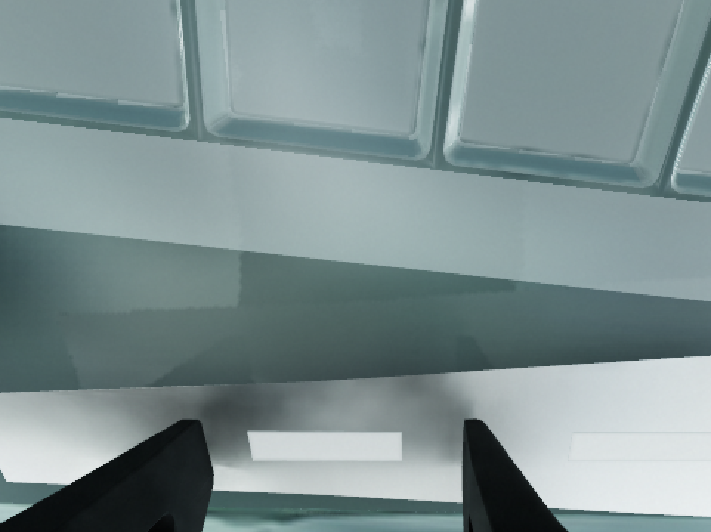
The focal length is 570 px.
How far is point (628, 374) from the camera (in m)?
0.092
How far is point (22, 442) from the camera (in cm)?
9.9
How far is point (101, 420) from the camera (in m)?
0.096
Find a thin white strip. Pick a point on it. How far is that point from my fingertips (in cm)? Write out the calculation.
Where the fingertips would meet: at (335, 447), depth ≈ 9.7 cm
Thin white strip: at (300, 447), depth ≈ 9.8 cm
Forward = object depth - fingertip depth = 9.8 - 9.7 = 0.1 cm
Right of the fingertips ≈ -0.6 cm
Down from the fingertips ≈ 0.0 cm
Straight-line distance = √(forward² + right² + down²) = √(0.1² + (-0.6)² + 0.0²) = 0.6 cm
